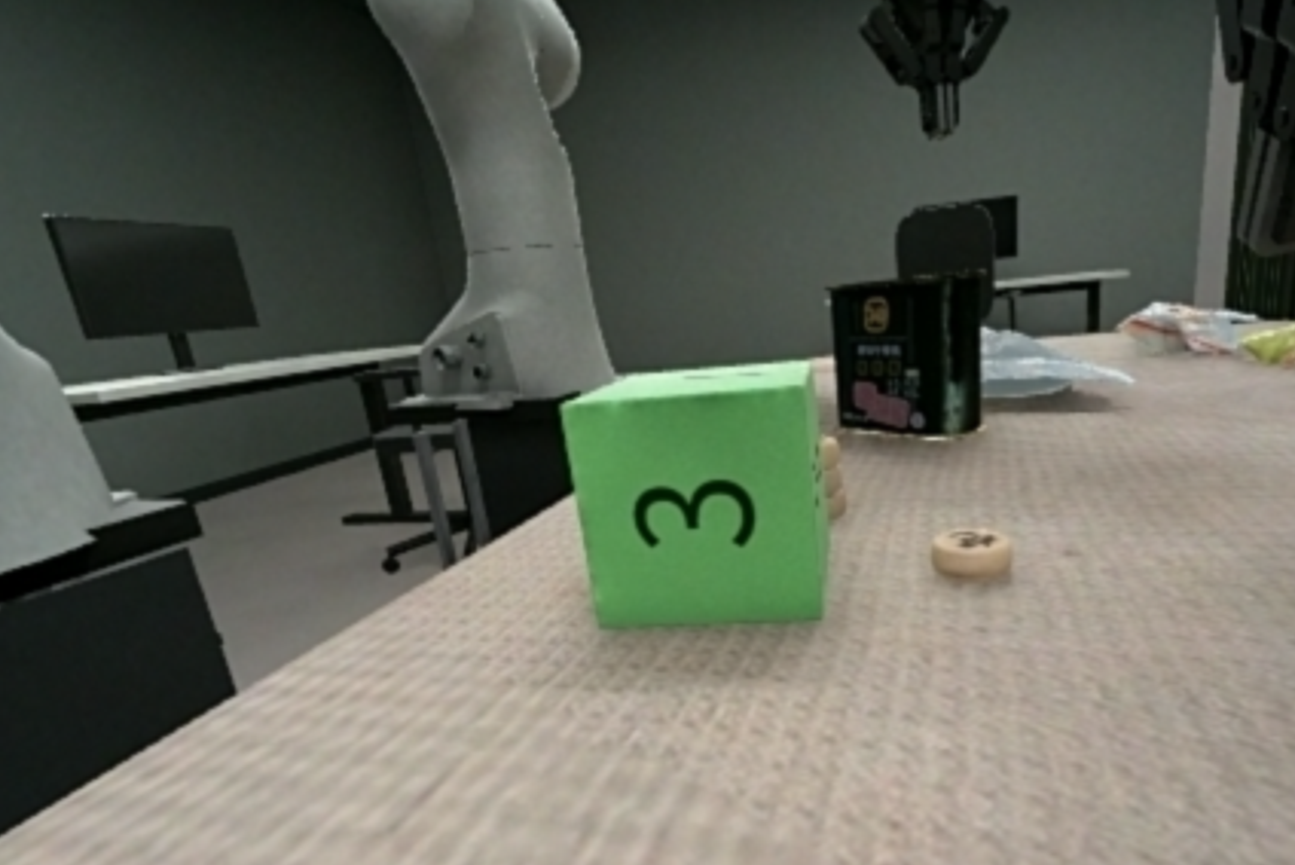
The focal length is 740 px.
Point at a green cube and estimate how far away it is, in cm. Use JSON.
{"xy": [682, 463], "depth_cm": 20.0}
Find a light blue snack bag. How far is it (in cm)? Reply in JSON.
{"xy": [1146, 328], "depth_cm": 67.4}
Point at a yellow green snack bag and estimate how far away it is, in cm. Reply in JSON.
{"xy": [1272, 346], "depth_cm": 57.1}
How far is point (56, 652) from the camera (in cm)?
31.5
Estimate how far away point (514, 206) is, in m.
0.666
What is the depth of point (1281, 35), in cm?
19.7
